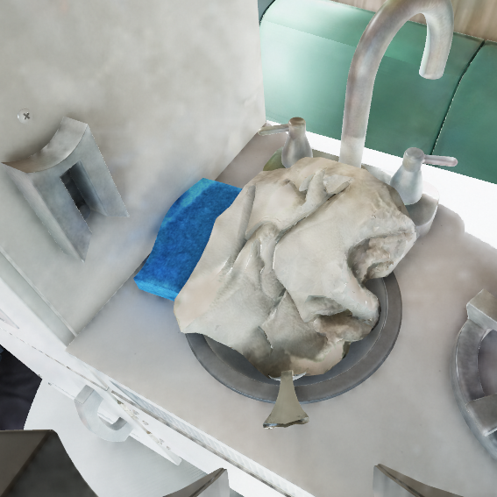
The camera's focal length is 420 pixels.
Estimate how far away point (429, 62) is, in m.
0.336
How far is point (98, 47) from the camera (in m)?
0.241
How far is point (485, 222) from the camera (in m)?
0.360
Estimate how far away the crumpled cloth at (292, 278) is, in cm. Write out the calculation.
Actual size ~ 16.1 cm
Endpoints: (249, 362), (351, 165)
Size in the image = sqrt((351 - 249)**2 + (362 - 165)**2) = 222 px
Depth = focal length * actual size / size in the image = 420 * 16.1 / 222 = 30.5 cm
